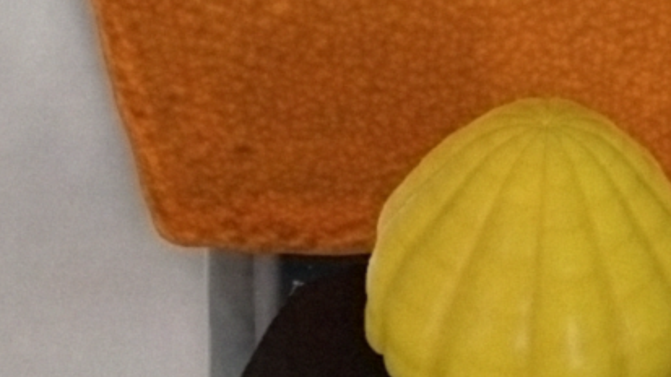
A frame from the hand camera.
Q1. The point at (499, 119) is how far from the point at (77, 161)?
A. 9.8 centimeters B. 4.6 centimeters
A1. A. 9.8 centimeters

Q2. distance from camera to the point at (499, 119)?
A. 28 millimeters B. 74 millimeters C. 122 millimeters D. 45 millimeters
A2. C. 122 millimeters

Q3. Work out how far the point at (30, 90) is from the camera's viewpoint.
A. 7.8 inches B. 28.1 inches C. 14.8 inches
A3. A. 7.8 inches

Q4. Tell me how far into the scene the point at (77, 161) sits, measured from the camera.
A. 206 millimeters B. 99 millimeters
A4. A. 206 millimeters

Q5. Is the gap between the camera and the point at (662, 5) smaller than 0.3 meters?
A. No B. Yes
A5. B. Yes

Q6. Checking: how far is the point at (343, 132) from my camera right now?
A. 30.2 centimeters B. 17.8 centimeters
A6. B. 17.8 centimeters

